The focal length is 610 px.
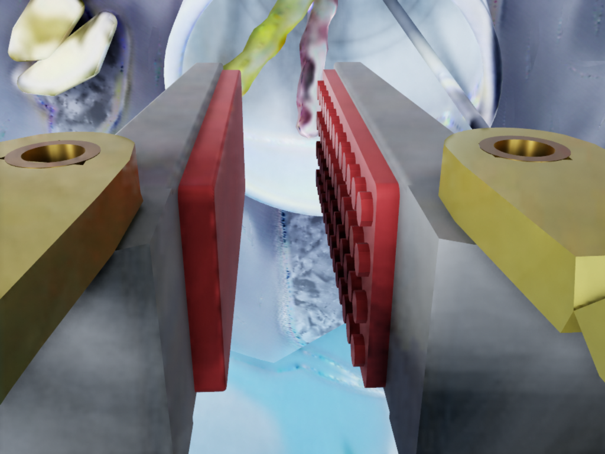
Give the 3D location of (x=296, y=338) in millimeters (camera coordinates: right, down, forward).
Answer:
(-3, 68, 375)

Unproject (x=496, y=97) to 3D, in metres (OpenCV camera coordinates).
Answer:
(0.044, -0.029, 0.138)

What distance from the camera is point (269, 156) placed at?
176mm

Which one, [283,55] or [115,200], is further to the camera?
[283,55]

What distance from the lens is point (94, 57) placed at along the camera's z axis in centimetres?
22.1

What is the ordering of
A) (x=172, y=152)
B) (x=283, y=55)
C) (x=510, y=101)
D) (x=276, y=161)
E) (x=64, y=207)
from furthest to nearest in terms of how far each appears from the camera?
(x=510, y=101) → (x=283, y=55) → (x=276, y=161) → (x=172, y=152) → (x=64, y=207)

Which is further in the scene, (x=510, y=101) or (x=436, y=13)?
(x=510, y=101)

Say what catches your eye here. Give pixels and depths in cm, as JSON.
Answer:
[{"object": "pale yellow chunks", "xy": [42, 23], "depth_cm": 21.4}]

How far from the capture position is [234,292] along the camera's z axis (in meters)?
0.075

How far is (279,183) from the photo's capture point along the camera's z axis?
0.171 metres

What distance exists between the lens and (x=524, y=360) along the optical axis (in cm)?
4.3

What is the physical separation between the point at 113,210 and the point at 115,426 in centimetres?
1.7

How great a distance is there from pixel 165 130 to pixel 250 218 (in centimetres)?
23.7

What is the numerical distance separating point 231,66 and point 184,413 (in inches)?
5.10

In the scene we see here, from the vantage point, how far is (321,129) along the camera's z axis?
0.310ft

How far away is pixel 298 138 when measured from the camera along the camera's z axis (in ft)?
0.609

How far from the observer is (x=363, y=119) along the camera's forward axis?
0.071 meters
